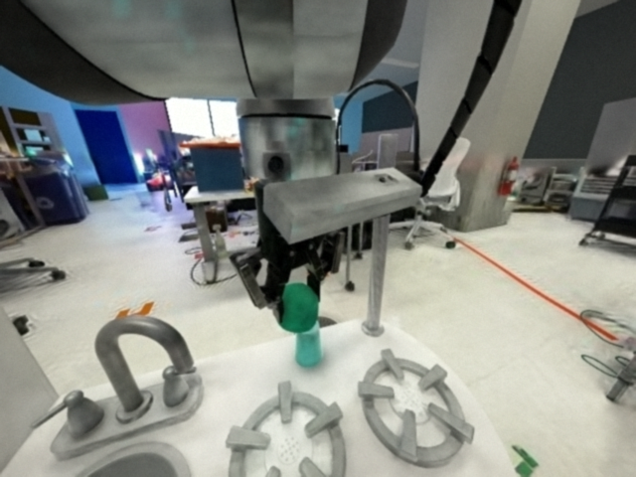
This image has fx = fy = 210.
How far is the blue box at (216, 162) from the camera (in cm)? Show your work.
True size ~ 26.7 cm
Opposite edges: (215, 146), (218, 192)
Apparent size = sqrt((218 - 215)**2 + (192 - 146)**2) = 46 px
Depth = focal length * true size / apparent size = 210 * 26.7 / 46 = 121.9 cm
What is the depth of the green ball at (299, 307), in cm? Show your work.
True size ~ 6.2 cm
Opposite edges: (293, 332), (306, 284)
Apparent size = sqrt((306 - 293)**2 + (332 - 284)**2) = 50 px
Depth = focal length * true size / apparent size = 210 * 6.2 / 50 = 26.0 cm
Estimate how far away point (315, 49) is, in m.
0.083
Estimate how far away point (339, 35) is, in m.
0.080
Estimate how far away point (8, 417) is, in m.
0.255
